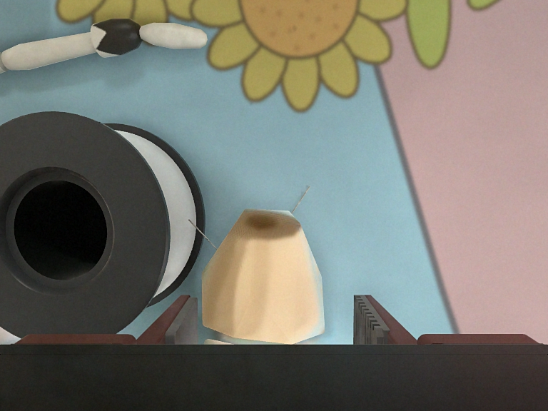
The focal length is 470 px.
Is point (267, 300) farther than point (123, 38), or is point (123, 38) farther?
point (123, 38)

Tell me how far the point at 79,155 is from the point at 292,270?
0.085 meters

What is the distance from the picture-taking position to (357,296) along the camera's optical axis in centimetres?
17.6

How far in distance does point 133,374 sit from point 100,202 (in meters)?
0.102

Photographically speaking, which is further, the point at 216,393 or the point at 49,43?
the point at 49,43

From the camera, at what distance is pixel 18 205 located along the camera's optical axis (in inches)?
6.86

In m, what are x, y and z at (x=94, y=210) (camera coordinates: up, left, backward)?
(-0.002, 0.081, -0.212)

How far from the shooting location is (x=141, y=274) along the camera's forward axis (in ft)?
0.542

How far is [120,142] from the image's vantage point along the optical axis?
0.163 metres

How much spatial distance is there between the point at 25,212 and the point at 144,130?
0.192 ft

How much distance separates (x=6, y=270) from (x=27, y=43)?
9.9cm

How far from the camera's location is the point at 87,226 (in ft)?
0.699

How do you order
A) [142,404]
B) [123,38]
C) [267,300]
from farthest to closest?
1. [123,38]
2. [267,300]
3. [142,404]

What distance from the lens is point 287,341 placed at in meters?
0.165

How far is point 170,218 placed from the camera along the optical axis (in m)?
0.175

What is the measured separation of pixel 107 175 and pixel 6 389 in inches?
3.89

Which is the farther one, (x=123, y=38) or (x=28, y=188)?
(x=123, y=38)

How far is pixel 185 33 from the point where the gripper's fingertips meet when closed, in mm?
122

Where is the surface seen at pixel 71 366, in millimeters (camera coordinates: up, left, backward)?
(-29, 36, -84)

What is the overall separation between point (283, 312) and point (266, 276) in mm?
14

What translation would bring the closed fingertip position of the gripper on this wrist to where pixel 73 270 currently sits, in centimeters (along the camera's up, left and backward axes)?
(1.8, 8.1, -0.9)

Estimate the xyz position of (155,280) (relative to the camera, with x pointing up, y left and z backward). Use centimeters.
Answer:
(-2.6, 4.2, -16.5)

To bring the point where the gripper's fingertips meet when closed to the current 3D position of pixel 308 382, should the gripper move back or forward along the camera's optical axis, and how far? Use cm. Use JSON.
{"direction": "back", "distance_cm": 10.2}

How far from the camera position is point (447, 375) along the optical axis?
0.263 ft

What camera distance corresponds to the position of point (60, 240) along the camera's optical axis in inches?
7.91

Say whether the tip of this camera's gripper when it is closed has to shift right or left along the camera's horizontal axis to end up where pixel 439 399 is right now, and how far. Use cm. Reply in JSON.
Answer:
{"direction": "right", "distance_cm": 2.5}

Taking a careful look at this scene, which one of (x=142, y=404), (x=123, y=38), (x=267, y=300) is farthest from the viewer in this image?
(x=123, y=38)
